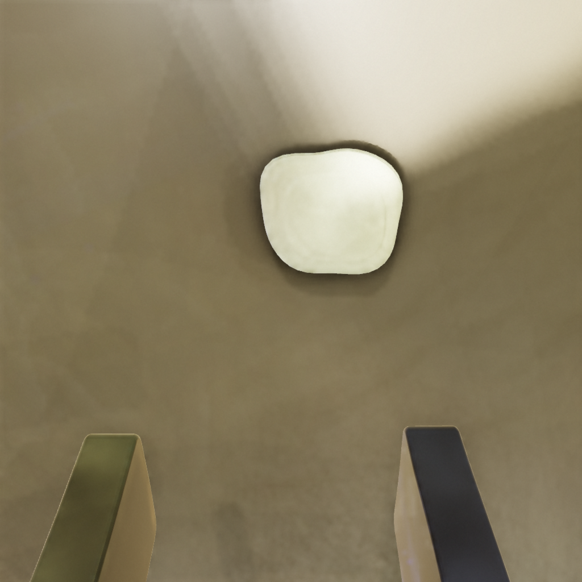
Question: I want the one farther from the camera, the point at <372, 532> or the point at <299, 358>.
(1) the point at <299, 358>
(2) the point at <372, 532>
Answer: 2

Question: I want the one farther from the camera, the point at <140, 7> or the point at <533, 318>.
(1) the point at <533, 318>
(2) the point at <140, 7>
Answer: 1

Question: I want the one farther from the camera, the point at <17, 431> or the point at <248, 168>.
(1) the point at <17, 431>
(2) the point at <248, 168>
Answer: 1

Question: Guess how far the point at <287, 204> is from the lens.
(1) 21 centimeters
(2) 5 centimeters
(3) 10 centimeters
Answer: 3

